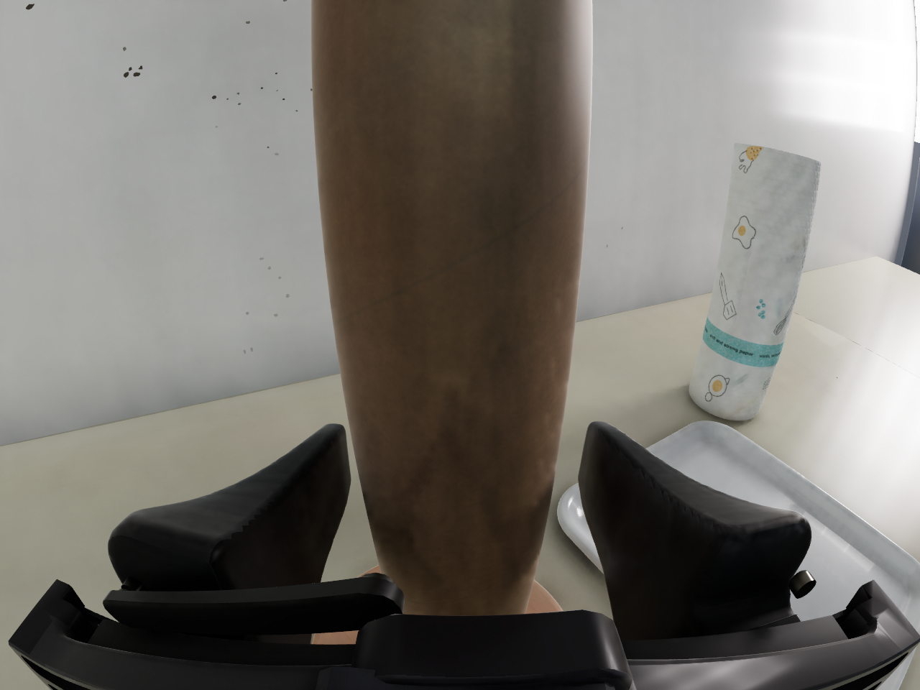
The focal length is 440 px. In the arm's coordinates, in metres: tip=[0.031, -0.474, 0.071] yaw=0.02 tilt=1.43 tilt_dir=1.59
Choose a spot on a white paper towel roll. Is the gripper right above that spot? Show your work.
White paper towel roll: at (758, 219)
Where the gripper would land: (464, 638)
Gap right in the picture: about 0.235 m
Gap up in the picture: about 0.206 m
Picture right, in the arm's axes = (cos(yaw), sin(yaw)) = (cos(0.02), sin(0.02)) = (1.000, 0.020)
Picture up, in the arm's axes = (-sin(yaw), cos(yaw)) = (-0.020, 1.000)
Move = gap right * picture right + gap up * picture up = 0.235 * (1.000, 0.020) + 0.206 * (-0.020, 1.000) = (0.231, 0.211) m
Goal = tip + move = (0.031, -0.474) + (0.231, 0.211) = (0.262, -0.263) m
Distance to move = sqrt(0.231^2 + 0.211^2) = 0.313 m
Lined up (within 0.02 m)? 0.313 >= 0.02, so no
